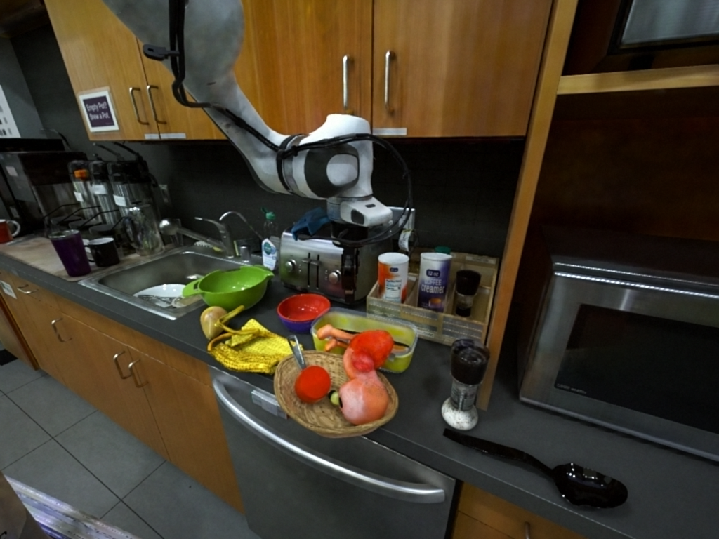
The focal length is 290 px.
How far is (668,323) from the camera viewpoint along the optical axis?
0.406m

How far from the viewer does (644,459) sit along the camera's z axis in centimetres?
45.8

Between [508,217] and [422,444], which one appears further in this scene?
[508,217]

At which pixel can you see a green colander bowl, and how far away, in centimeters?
[251, 288], 81.2 centimeters

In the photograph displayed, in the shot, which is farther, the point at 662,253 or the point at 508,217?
the point at 508,217

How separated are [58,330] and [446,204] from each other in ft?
5.537

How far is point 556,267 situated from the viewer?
461 mm

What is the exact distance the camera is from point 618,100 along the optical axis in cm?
38.2

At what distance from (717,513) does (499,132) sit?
632mm

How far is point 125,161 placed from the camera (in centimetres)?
127.6

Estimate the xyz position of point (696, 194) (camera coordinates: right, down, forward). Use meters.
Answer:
(0.752, -0.168, 0.655)

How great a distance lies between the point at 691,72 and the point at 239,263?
1.260m

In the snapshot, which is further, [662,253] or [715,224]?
[715,224]

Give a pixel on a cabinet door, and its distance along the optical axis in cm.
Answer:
[119,381], 114.3 cm

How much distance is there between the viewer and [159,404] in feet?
3.388

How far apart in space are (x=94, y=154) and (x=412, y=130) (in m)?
1.684

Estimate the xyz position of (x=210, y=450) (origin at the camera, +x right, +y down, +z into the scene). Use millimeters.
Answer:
(-486, 595, 963)

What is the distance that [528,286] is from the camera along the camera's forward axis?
2.294 feet

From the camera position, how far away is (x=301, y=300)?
33.60 inches
